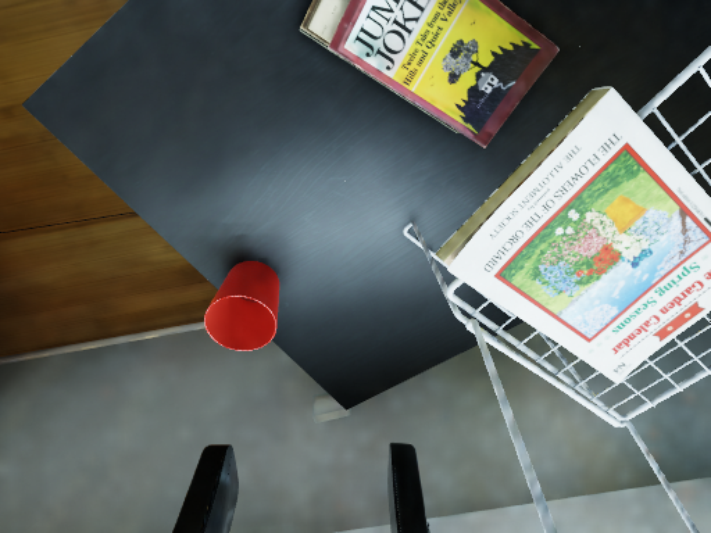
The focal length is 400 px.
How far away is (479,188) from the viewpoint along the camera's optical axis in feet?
1.472

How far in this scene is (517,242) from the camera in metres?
0.252

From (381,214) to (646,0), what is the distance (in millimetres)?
314

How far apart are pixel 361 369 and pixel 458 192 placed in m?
0.293

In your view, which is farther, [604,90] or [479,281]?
[479,281]

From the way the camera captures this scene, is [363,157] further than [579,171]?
Yes

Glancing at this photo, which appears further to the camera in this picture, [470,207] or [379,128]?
[470,207]

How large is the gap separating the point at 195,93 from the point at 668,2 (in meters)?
0.450

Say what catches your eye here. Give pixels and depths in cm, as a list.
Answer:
- red plastic cup (253, 288): 42.4 cm
- white wire rack (697, 376): 35.4 cm
- yellow paperback book (461, 60): 35.4 cm
- white wire shelf (477, 331): 27.8 cm

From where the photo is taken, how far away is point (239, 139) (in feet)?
1.340

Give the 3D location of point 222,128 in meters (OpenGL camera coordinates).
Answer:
(-0.134, 0.140, -0.402)

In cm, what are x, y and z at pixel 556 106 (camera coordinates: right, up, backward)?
(20.6, 16.4, -40.7)

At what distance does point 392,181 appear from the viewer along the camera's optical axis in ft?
1.442

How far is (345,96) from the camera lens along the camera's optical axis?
392 mm

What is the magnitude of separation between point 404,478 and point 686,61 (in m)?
0.500

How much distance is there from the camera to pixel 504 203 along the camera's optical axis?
0.238 m

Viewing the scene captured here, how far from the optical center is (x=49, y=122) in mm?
391

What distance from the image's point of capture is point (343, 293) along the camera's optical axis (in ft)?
1.686
